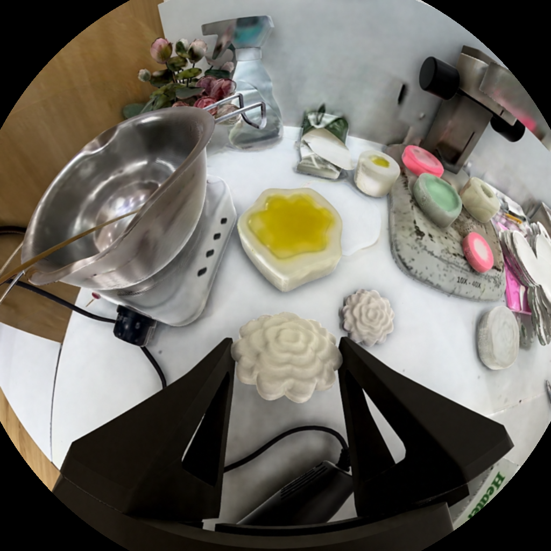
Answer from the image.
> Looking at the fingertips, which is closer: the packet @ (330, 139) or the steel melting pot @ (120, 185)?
the steel melting pot
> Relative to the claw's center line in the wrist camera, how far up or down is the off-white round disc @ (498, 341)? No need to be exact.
down by 4 centimeters
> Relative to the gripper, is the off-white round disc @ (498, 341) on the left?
nope
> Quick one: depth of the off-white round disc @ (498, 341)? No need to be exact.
~12 centimeters
